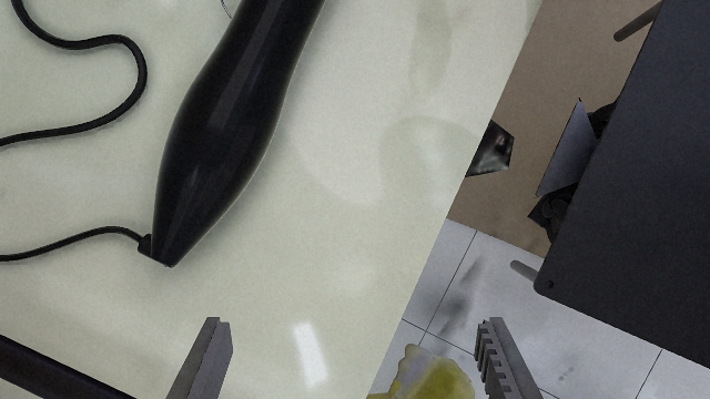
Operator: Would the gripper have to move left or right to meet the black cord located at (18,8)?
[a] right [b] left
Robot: [b]
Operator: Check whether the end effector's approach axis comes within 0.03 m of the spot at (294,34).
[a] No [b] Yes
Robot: [a]
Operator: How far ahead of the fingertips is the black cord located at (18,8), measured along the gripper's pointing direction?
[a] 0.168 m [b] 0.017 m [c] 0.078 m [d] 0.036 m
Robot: [a]
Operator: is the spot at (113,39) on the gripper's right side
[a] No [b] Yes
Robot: [a]
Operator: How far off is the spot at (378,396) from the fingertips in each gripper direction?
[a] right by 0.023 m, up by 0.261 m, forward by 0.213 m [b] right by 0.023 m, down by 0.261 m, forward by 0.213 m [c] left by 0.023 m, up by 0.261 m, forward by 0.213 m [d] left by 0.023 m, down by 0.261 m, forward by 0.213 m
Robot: [b]
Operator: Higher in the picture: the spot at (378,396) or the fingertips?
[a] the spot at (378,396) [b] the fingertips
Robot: [b]
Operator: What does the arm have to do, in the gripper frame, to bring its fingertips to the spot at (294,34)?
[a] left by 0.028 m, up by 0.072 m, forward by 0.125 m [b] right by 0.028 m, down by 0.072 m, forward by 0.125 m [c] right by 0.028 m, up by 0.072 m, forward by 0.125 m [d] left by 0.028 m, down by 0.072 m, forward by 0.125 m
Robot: [a]
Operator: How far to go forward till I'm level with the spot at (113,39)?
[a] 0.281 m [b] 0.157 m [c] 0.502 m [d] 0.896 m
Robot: [b]
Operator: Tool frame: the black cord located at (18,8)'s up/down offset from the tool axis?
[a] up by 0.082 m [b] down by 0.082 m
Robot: [a]
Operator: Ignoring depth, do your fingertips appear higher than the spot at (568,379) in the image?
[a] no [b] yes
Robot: [b]
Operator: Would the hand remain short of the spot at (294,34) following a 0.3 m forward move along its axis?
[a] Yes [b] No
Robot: [b]
